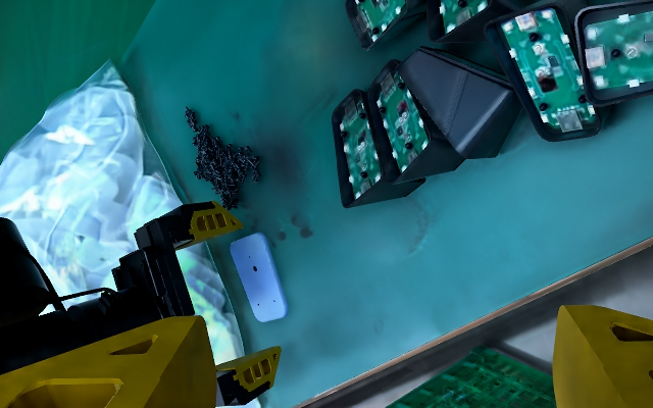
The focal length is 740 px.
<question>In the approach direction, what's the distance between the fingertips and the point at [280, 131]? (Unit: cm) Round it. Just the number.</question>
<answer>40</answer>
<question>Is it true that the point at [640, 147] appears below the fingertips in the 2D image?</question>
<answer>No.</answer>
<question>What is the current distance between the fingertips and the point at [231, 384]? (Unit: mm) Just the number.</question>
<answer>427</answer>
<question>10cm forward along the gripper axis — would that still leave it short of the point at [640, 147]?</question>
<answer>Yes.</answer>
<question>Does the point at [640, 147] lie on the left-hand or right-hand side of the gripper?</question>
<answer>right</answer>
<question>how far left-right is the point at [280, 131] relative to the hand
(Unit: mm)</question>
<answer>60 to the left</answer>
